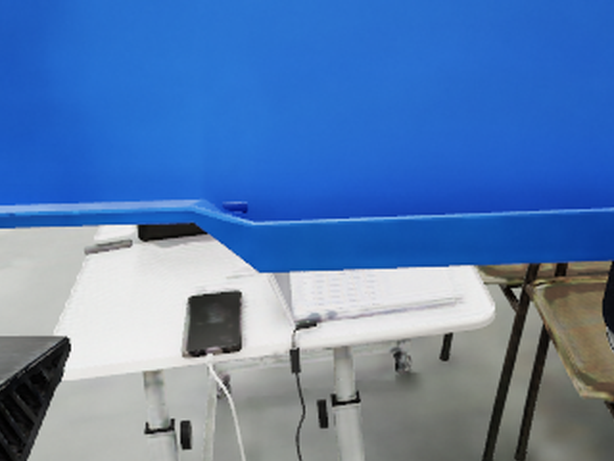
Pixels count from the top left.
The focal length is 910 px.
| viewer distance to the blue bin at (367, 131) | 0.18 meters |
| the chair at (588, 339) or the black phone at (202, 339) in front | The black phone |
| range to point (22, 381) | 0.16 meters |
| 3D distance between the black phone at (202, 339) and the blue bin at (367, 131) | 1.06 meters |
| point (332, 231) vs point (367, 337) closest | Point (332, 231) |
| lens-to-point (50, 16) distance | 0.19 meters |
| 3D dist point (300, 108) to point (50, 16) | 0.06 meters |
